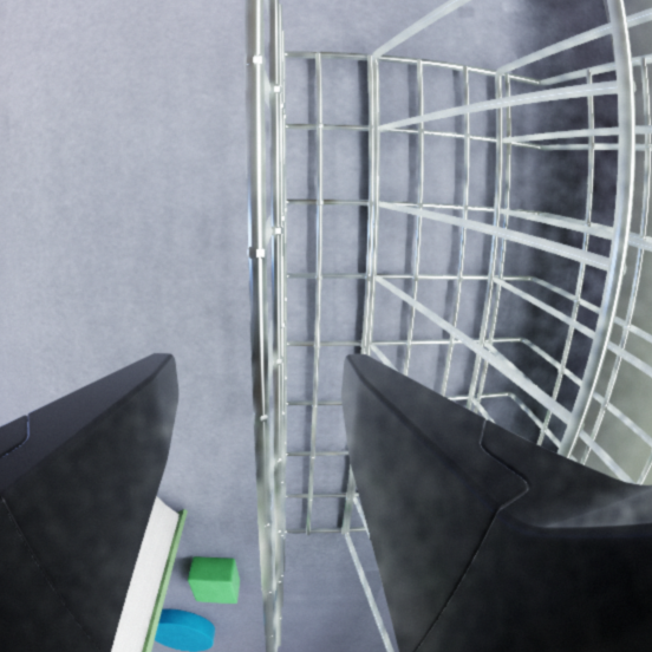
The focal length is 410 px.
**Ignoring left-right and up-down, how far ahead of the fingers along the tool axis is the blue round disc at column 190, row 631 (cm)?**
6.6 centimeters

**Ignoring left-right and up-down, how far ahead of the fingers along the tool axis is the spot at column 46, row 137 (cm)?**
9.4 centimeters

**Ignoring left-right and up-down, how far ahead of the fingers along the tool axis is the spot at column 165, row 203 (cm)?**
9.0 centimeters

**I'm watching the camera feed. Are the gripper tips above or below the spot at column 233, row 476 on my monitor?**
above

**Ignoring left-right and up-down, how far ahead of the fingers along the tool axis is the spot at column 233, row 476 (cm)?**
8.5 centimeters

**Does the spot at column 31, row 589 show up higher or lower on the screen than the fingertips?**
lower

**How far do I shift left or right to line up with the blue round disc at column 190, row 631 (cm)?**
5.8 centimeters to the left

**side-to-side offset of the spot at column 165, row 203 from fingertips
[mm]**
40 millimeters to the left

